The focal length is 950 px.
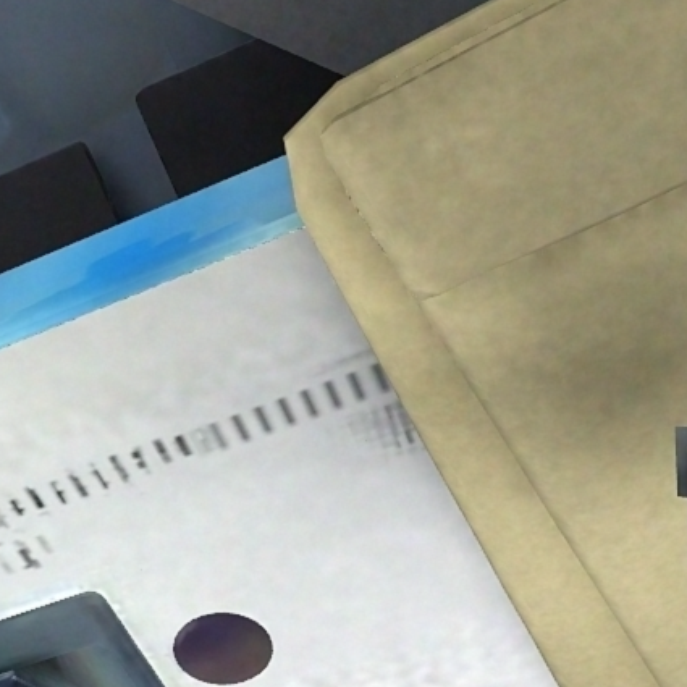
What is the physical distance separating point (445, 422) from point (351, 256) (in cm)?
4.0

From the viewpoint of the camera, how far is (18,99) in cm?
85.5

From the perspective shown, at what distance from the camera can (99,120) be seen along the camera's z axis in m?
0.873

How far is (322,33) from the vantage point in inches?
17.89

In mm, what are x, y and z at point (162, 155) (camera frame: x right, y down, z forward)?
(-163, -169, 843)

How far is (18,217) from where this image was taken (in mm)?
860

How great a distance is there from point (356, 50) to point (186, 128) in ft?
1.333

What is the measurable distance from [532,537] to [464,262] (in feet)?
0.227

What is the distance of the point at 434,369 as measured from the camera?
181 mm

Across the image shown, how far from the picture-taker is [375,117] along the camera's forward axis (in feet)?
0.499

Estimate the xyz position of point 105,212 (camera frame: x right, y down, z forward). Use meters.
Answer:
(-0.219, -0.121, 0.861)

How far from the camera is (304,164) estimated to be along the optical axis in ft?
0.526

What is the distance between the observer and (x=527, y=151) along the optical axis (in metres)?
0.156

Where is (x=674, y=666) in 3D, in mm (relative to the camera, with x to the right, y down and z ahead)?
(74, 73, 224)

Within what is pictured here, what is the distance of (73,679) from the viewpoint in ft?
0.825

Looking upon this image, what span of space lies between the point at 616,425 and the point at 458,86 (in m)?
0.073

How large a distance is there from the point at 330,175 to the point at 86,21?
0.751 metres
